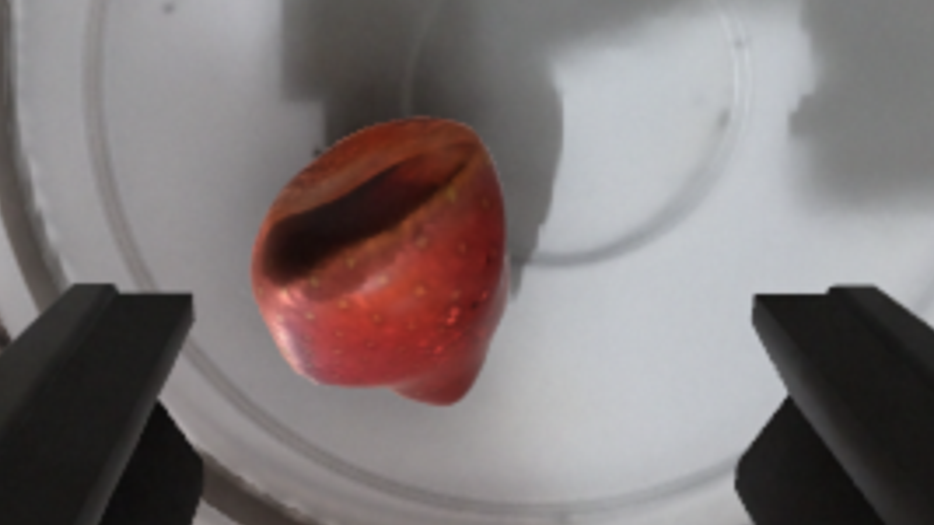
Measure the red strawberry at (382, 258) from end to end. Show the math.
Actual size: about 3.8 cm
Edge pixels: (359, 387), (409, 119)
Apparent size = sqrt((409 - 359)^2 + (387 - 119)^2) = 273 px
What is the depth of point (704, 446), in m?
0.179
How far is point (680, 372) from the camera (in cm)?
17.5
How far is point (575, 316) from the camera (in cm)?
16.9
